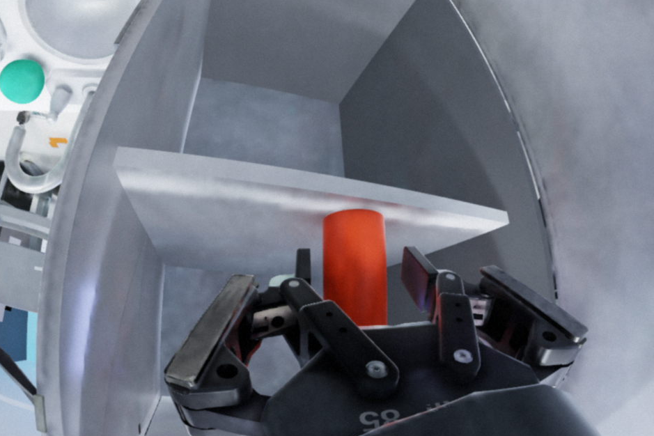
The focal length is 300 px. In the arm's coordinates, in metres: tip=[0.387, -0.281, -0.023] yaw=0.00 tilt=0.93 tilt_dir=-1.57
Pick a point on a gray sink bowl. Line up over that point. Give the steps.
Gray sink bowl: pixel (58, 16)
Spot straight below the gripper: (353, 226)
Gap right in the image ≈ -0.321 m
Gap up in the image ≈ 0.041 m
Image right, in the arm's axes = (cos(yaw), sin(yaw)) = (cos(0.00), sin(0.00)) = (1.000, 0.000)
Image up, in the arm's axes = (-sin(yaw), cos(yaw)) = (0.000, 1.000)
Move = gap right × image right + gap up × image up = -0.321 × (1.000, 0.000) + 0.041 × (0.000, 1.000) = (-0.321, 0.041) m
Target = tip + move = (0.387, -0.281) + (-0.321, 0.041) = (0.066, -0.240) m
Length of the move = √((-0.321)² + 0.041²) = 0.324 m
Lined up to begin with (within 0.02 m)? 0.324 ≥ 0.02, so no
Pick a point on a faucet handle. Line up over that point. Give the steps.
Faucet handle: pixel (61, 91)
Spot straight below the gripper: (353, 226)
Gap right in the image ≈ -0.335 m
Gap up in the image ≈ -0.038 m (measured parallel to the ground, though from here the point appears above the landing spot)
Image right, in the arm's axes = (cos(yaw), sin(yaw)) = (cos(0.00), sin(0.00)) = (1.000, 0.000)
Image up, in the arm's axes = (-sin(yaw), cos(yaw)) = (0.000, 1.000)
Move = gap right × image right + gap up × image up = -0.335 × (1.000, 0.000) + (-0.038) × (0.000, 1.000) = (-0.335, -0.038) m
Target = tip + move = (0.387, -0.281) + (-0.335, -0.038) = (0.052, -0.319) m
Length of the move = √((-0.335)² + (-0.038)²) = 0.337 m
Lined up to begin with (within 0.02 m)? 0.337 ≥ 0.02, so no
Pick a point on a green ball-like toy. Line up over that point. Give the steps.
Green ball-like toy: pixel (24, 80)
Spot straight below the gripper: (353, 226)
Gap right in the image ≈ -0.354 m
Gap up in the image ≈ 0.013 m
Image right, in the arm's axes = (cos(yaw), sin(yaw)) = (cos(0.00), sin(0.00)) = (1.000, 0.000)
Image up, in the arm's axes = (-sin(yaw), cos(yaw)) = (0.000, 1.000)
Move = gap right × image right + gap up × image up = -0.354 × (1.000, 0.000) + 0.013 × (0.000, 1.000) = (-0.354, 0.013) m
Target = tip + move = (0.387, -0.281) + (-0.354, 0.013) = (0.033, -0.268) m
Length of the move = √((-0.354)² + 0.013²) = 0.354 m
Lined up to begin with (within 0.02 m)? 0.354 ≥ 0.02, so no
